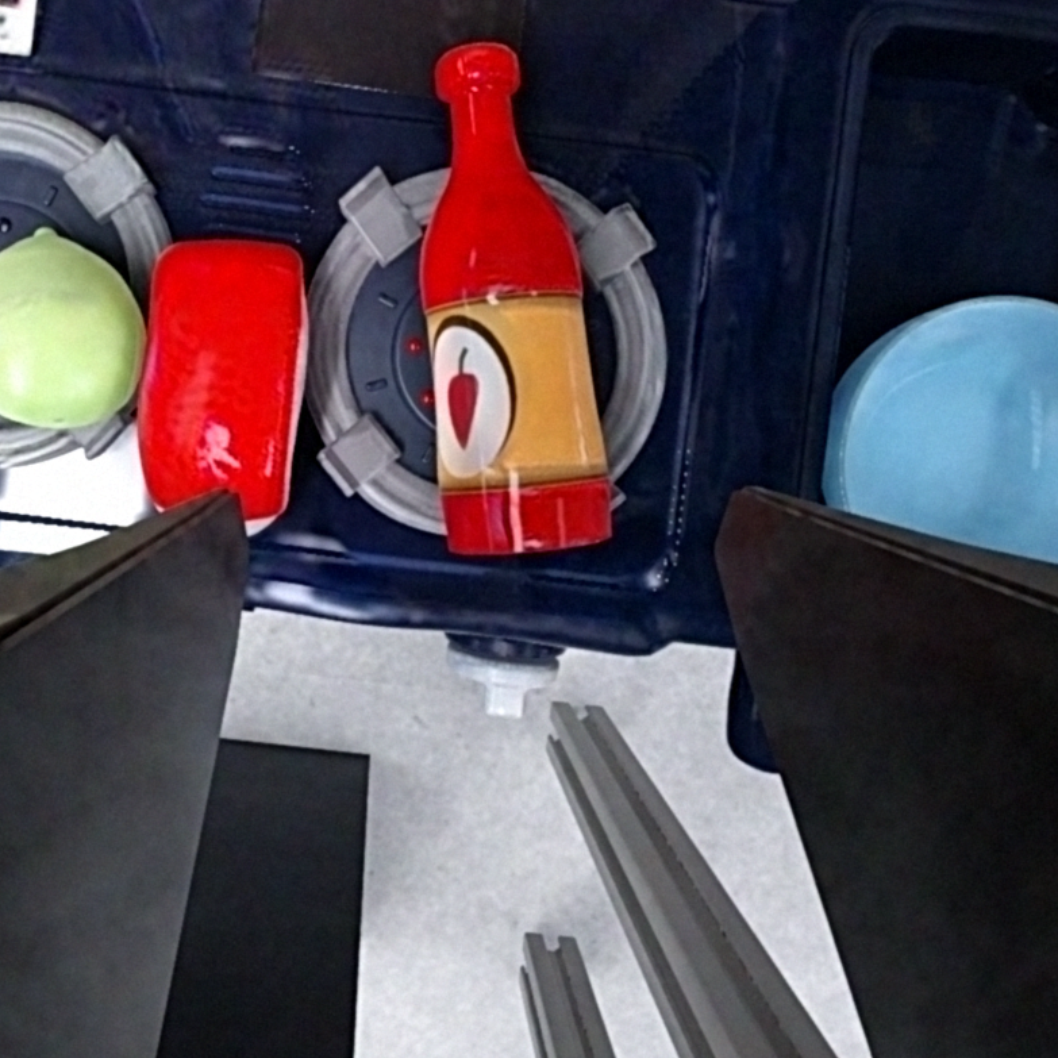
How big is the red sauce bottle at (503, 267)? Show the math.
Actual span ≈ 9.8 cm
Edges: (483, 43), (530, 550)
Apparent span = sqrt((530 - 483)^2 + (550 - 43)^2) = 509 px
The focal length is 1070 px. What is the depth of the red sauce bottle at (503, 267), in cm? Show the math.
Depth = focal length * actual span / apparent span = 1070 * 9.8 / 509 = 20.6 cm
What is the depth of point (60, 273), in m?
0.199
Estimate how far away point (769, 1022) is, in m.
0.390
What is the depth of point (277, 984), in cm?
45.3
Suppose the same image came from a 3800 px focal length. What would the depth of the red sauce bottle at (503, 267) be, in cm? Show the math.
Depth = focal length * actual span / apparent span = 3800 * 9.8 / 509 = 73.2 cm
